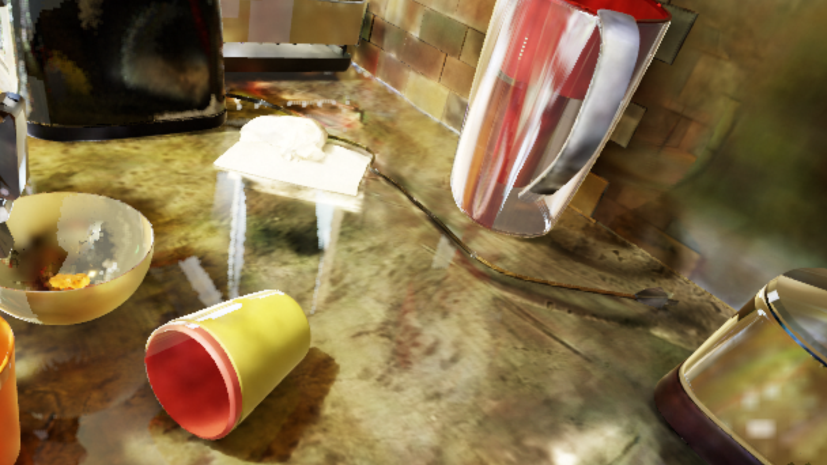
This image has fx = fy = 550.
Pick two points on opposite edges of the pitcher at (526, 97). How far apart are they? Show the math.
Physical size ~ 15.4 cm
Edges: (473, 82), (615, 124)
Size in pixels = sqrt((615 - 473)**2 + (124 - 82)**2) = 148 px
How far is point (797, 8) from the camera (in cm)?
49.1
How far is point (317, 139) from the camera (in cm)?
67.3
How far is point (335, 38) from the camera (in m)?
0.89
